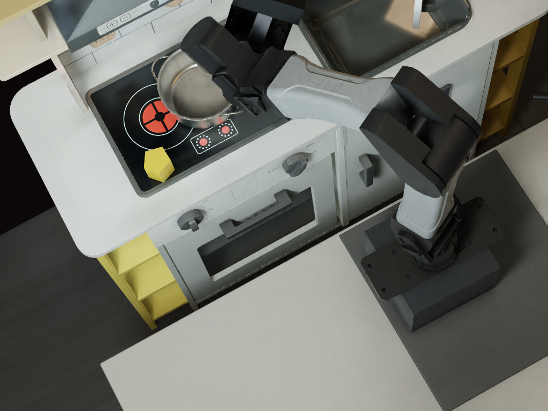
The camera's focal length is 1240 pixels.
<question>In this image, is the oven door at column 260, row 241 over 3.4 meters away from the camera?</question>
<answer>No.</answer>
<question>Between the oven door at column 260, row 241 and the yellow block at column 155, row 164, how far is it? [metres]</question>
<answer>0.45 meters.</answer>
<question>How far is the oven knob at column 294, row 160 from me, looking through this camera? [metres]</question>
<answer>1.85 meters.</answer>
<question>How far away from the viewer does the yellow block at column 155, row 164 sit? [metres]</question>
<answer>1.77 meters.</answer>
